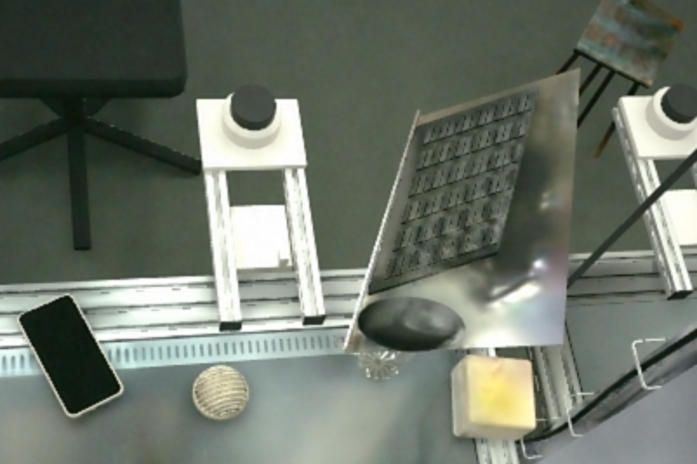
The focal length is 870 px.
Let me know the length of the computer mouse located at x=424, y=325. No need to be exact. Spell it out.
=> eleven centimetres
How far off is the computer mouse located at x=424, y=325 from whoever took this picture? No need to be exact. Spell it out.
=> eighty-five centimetres
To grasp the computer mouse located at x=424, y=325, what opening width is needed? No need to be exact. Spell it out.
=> six centimetres
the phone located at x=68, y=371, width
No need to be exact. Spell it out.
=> eight centimetres
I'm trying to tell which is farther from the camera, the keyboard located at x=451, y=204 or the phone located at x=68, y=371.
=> the phone
